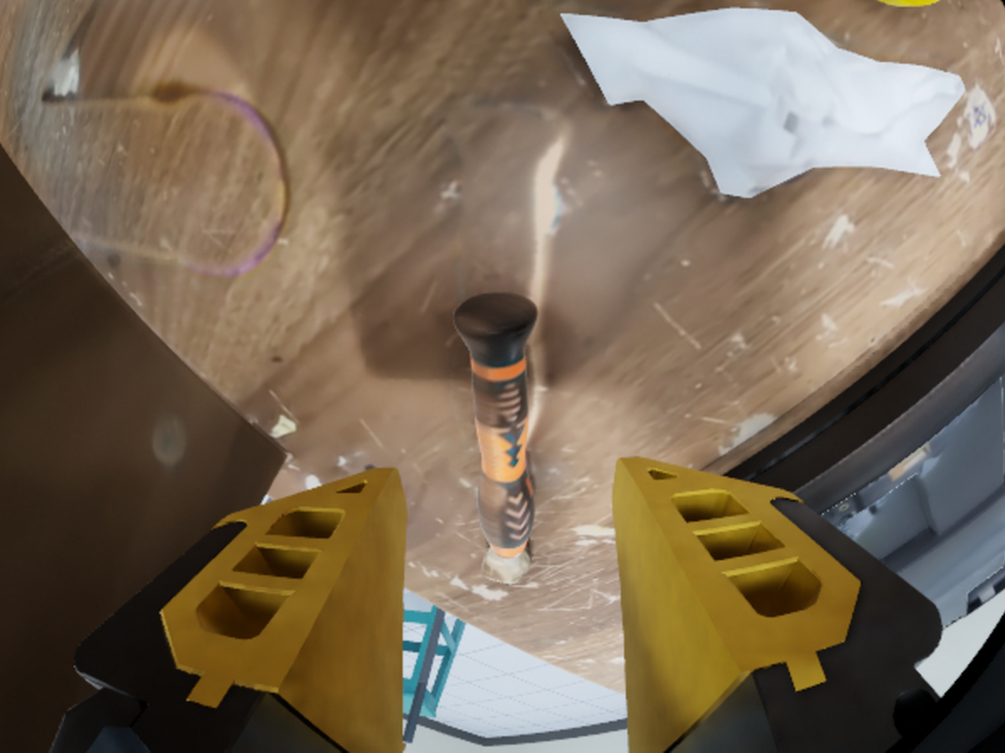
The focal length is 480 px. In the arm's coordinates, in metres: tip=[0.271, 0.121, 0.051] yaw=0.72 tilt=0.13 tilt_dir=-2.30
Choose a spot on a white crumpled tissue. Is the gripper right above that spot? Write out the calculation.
White crumpled tissue: at (779, 106)
Where the gripper would land: (520, 387)
Offset right in the image ≈ 0.062 m
Offset up in the image ≈ 0.072 m
Image right, in the arm's axes = (cos(yaw), sin(yaw)) = (cos(0.72), sin(0.72)) = (0.752, 0.659)
Image up, in the arm's axes = (-sin(yaw), cos(yaw)) = (-0.659, 0.752)
Move = offset right × image right + offset up × image up = 0.062 × (0.752, 0.659) + 0.072 × (-0.659, 0.752) = (-0.001, 0.095) m
Target = tip + move = (0.271, 0.121) + (-0.001, 0.095) = (0.270, 0.216) m
Distance to move = √((-0.001)² + 0.095²) = 0.095 m
Lined up (within 0.02 m)? 0.095 ≥ 0.02, so no
